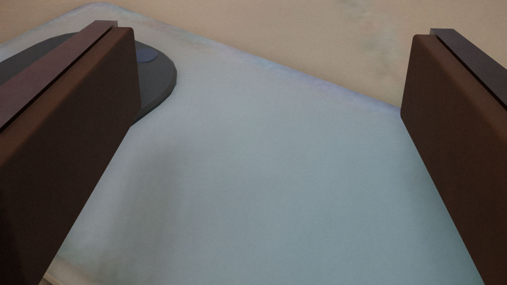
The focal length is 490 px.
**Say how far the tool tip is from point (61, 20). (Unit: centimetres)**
8.5 centimetres

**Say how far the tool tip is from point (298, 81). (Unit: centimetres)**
3.5 centimetres

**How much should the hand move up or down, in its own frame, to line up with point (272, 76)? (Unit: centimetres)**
1.4 centimetres down

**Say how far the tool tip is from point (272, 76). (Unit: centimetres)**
3.6 centimetres

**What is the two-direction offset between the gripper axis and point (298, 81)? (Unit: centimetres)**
0.7 centimetres right; 1.4 centimetres down

